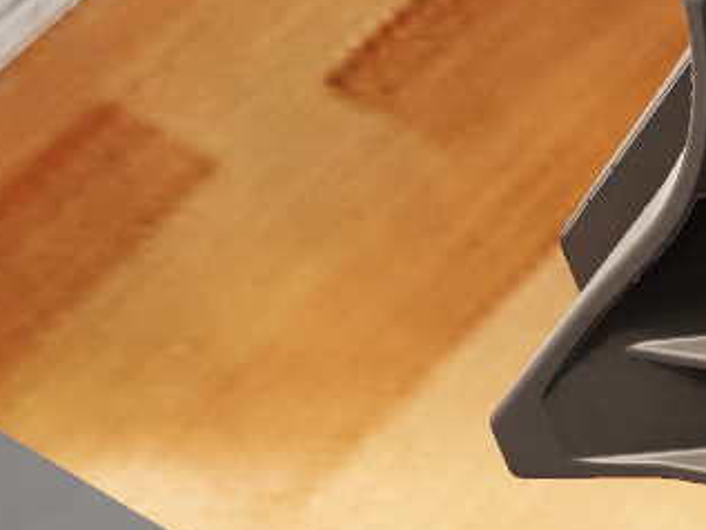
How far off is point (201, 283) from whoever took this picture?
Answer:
Close to 108.0 centimeters.
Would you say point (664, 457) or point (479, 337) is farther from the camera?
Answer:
Probably point (479, 337).
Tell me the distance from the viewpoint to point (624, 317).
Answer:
Estimated at 88.3 centimeters.
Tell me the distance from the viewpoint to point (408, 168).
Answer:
111.2 centimeters.
